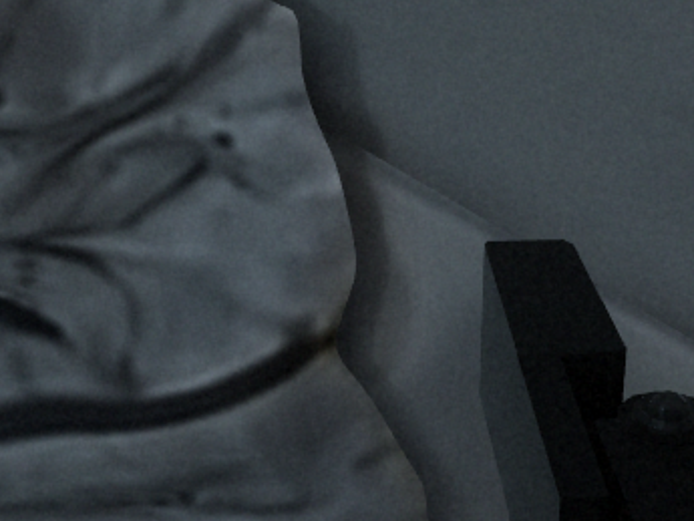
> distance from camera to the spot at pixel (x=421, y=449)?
approximately 19.3 cm
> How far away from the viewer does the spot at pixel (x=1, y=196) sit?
approximately 19.6 cm
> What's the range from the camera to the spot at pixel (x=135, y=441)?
approximately 18.5 cm
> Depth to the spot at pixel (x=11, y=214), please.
approximately 19.5 cm
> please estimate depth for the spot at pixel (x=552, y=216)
approximately 20.9 cm
